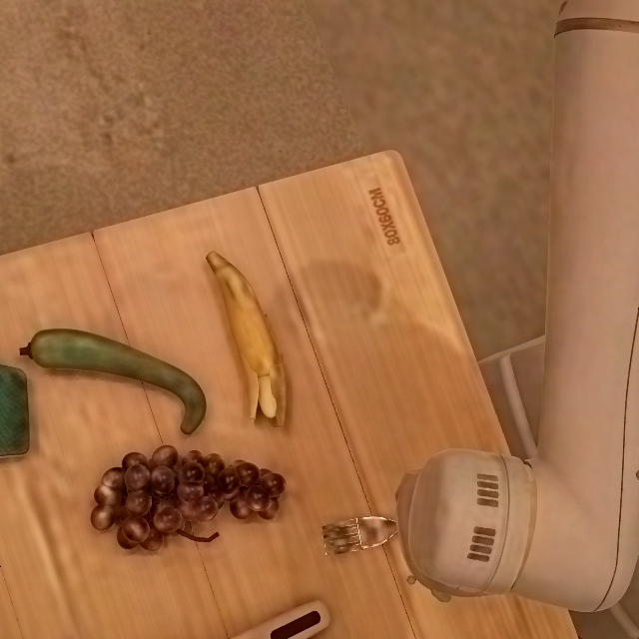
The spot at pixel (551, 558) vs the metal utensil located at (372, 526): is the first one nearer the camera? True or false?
true
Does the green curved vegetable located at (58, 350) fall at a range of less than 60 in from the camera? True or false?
true
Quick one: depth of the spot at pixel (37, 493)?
33.7 in
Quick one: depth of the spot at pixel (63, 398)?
34.5 in
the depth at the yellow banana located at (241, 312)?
35.7 in
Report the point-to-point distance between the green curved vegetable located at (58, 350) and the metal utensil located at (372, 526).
11.9 in
